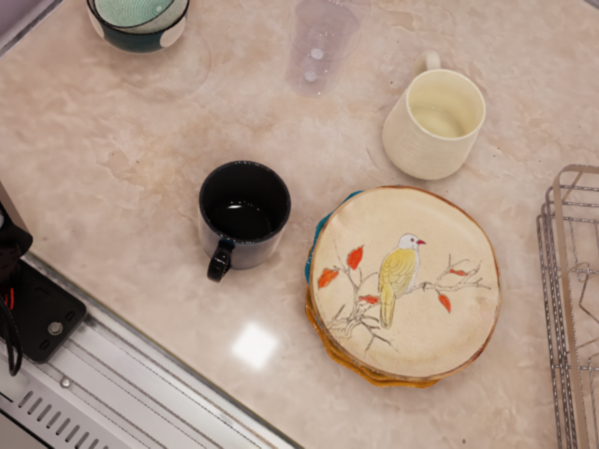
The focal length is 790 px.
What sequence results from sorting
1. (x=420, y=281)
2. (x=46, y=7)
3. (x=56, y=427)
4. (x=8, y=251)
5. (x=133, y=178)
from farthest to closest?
(x=46, y=7) → (x=133, y=178) → (x=420, y=281) → (x=56, y=427) → (x=8, y=251)

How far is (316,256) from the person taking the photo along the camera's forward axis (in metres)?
0.766

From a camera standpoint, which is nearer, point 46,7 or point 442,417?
point 442,417

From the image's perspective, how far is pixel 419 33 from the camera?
0.993 m

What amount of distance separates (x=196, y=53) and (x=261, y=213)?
22.2cm

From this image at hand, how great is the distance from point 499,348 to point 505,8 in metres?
0.460

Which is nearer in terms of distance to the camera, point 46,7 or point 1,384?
point 1,384

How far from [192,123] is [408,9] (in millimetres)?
326

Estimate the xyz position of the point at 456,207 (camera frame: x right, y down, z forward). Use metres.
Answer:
(0.161, -0.018, 0.814)

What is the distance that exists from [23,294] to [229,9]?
427 mm

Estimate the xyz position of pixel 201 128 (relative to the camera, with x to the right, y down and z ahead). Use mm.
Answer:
(-110, -108, 891)

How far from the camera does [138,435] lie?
0.755 m

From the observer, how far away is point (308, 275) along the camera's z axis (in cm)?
76.8

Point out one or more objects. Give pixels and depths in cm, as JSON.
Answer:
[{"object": "clear drinking glass", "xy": [321, 80], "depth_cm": 88.6}, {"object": "metal wire dish rack", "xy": [584, 441], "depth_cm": 69.5}, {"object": "cream mug", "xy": [447, 105], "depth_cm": 92.6}, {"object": "dark blue mug", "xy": [249, 197], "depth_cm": 84.4}, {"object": "cream plate", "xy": [389, 269], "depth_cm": 79.5}, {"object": "dark green spotted bowl", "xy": [142, 43], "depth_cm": 86.6}]

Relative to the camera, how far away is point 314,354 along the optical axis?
31.68 inches

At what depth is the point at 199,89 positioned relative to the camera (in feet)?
2.992

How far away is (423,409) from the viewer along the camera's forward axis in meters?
0.799

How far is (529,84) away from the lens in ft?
3.236
